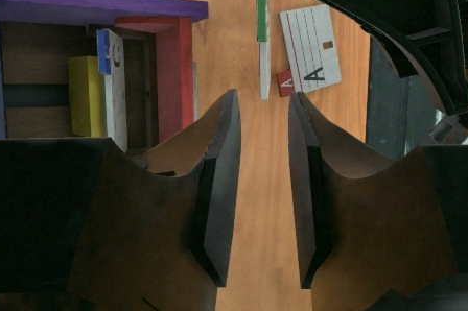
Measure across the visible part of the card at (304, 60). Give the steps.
Actual size: about 8.4 cm
Edges: (296, 9), (310, 90)
Size in pixels = sqrt((310 - 296)^2 + (90 - 9)^2) = 82 px
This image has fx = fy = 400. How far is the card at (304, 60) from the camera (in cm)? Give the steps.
Depth = focal length * actual size / size in pixels = 400 * 8.4 / 82 = 41.0 cm
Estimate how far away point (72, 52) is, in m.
0.291
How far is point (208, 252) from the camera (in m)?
0.076
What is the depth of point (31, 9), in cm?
22.7
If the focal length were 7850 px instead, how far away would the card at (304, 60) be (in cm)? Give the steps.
Depth = focal length * actual size / size in pixels = 7850 * 8.4 / 82 = 804.1 cm
